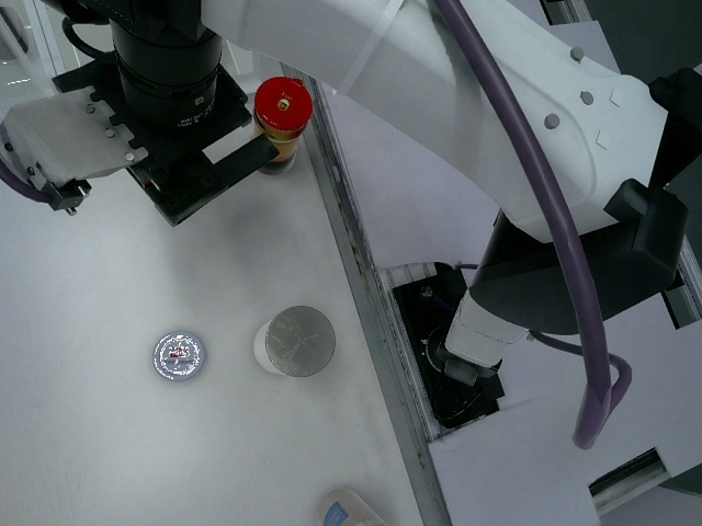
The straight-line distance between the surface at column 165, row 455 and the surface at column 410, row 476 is 32.0 cm.
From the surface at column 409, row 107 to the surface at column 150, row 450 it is 50.5 cm.
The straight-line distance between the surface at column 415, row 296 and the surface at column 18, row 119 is 48.0 cm.
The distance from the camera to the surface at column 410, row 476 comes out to 60.1 cm.
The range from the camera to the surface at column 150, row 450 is 50.7 cm.
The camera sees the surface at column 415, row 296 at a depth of 61.5 cm.
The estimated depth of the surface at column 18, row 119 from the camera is 25.2 cm.
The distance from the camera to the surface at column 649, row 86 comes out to 18.3 cm.
